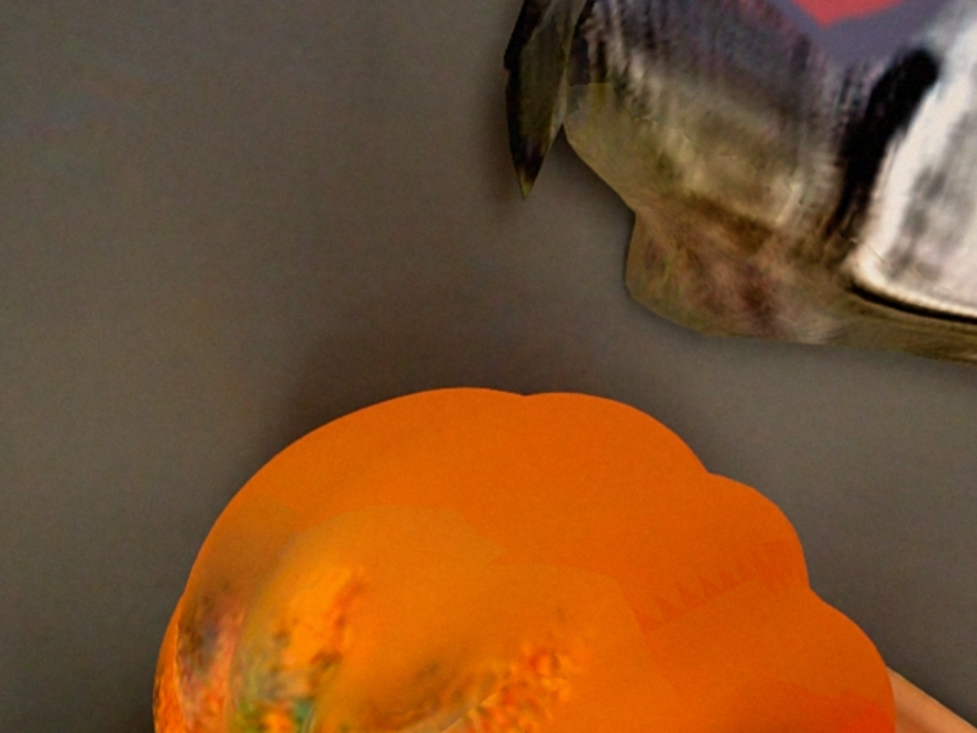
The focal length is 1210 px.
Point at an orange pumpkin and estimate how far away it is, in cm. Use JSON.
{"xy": [482, 587], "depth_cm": 9.3}
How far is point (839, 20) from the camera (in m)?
0.124
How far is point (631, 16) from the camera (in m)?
0.135
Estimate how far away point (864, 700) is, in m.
0.100
